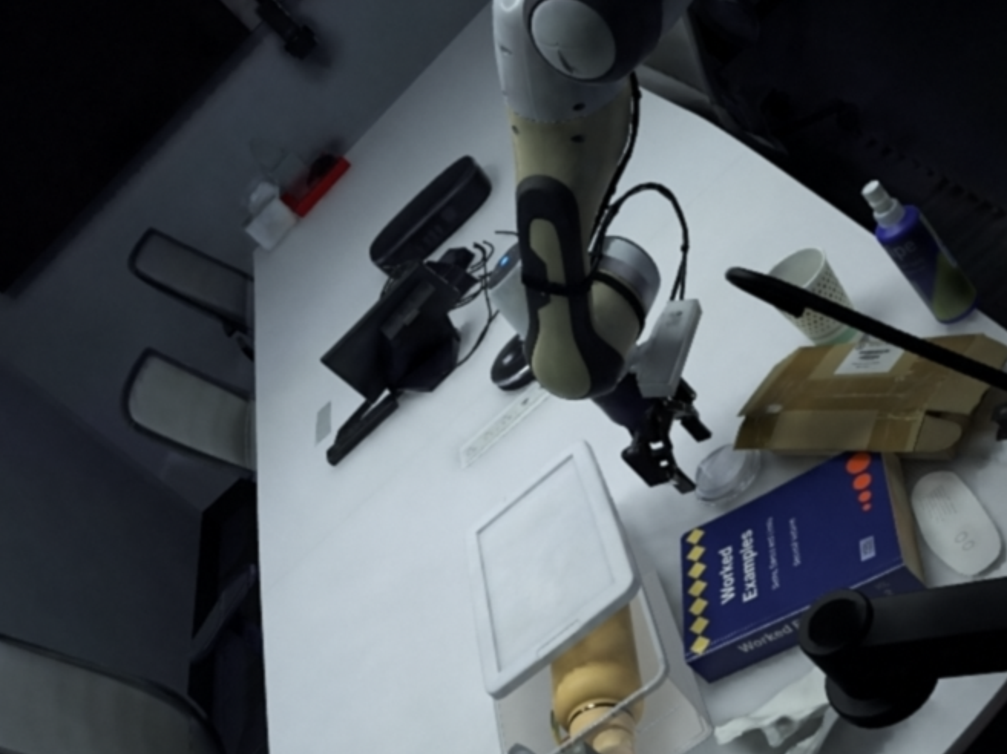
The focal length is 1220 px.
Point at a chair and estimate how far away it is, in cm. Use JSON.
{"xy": [223, 443], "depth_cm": 285.5}
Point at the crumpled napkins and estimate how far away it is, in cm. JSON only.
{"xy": [794, 699], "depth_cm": 114.2}
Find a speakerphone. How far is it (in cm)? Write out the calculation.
Location: (426, 224)
Edge pixels: (378, 267), (482, 170)
Size in the image = sqrt((482 - 378)^2 + (267 - 170)^2) = 142 px
Physical size: about 32.2 cm
Distance = focal length * physical size / size in the image = 1220 * 32.2 / 142 = 276.6 cm
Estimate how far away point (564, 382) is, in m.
1.20
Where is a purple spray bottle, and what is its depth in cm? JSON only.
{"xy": [958, 299], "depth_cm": 131.8}
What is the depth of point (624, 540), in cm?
129.6
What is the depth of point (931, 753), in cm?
101.0
